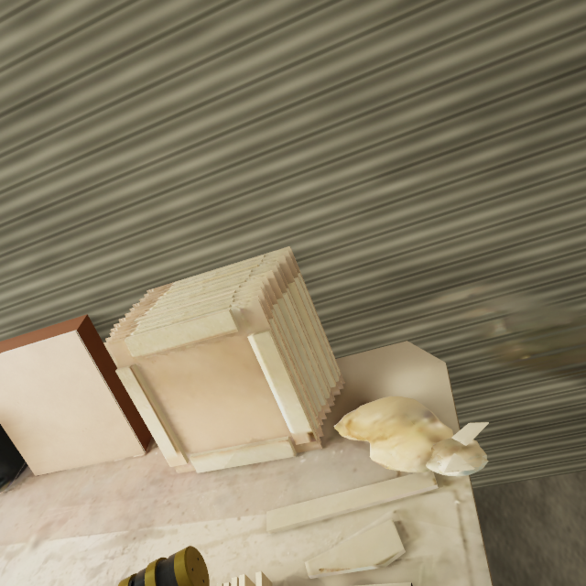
1. Range to the wooden panel located at 290,342?
Maybe 1.27 m.
2. What's the as-the-crow-flies distance from the spot at 135,342 to the square panel located at 62,398?
The distance is about 0.46 m.
3. Which one is more in the foreground, the long beige strip located at 310,513 or the square panel located at 62,398?
It looks like the long beige strip is nearer.
4. Say the depth of the spot at 224,326.
Depth: 1.18 m.
5. For the log: distance between the long beige strip located at 310,513 and the wooden panel located at 290,342?
Best guess: 0.40 m.
6. What's the depth to the spot at 418,460?
Estimated at 1.08 m.
